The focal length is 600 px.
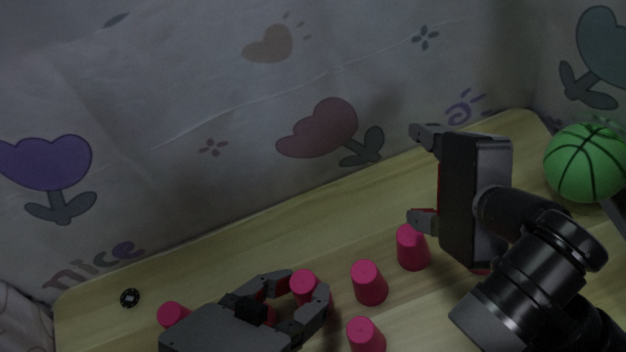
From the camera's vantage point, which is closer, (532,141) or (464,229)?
(464,229)

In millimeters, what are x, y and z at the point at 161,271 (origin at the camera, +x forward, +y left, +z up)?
(1138, 286, -181)

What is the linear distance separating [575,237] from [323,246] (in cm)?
66.3

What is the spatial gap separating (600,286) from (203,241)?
693 mm

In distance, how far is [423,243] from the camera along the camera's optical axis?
0.97 meters

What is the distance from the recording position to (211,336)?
783mm

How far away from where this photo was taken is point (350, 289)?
3.389 ft

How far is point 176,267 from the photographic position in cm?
113.5

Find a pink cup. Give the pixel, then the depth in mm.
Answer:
[370, 290], 962 mm

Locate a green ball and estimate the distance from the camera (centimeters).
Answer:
[596,163], 91.8 centimeters

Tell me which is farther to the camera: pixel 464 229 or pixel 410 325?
pixel 410 325

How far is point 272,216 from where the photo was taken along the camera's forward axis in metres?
1.14

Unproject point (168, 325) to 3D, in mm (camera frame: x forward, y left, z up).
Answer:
(983, 236, -244)

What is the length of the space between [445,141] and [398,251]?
0.33m

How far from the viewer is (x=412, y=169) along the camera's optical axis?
44.37 inches

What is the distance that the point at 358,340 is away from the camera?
2.948 ft

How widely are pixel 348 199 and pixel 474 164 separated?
0.51 metres

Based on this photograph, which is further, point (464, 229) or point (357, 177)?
point (357, 177)

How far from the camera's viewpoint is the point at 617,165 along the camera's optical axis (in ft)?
3.02
